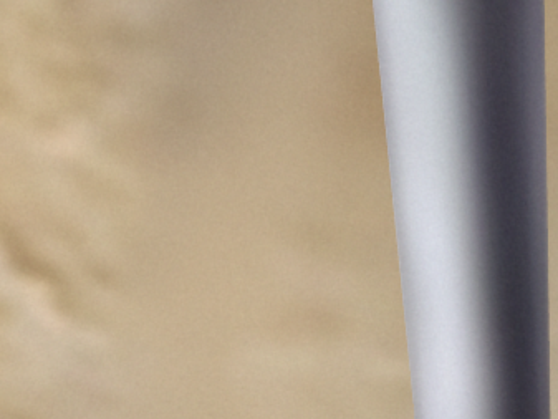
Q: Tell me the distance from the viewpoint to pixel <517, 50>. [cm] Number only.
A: 6.0
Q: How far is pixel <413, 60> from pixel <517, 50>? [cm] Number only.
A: 0.7
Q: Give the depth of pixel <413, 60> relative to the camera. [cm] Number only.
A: 6.1
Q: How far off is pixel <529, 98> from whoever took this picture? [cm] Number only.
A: 6.2
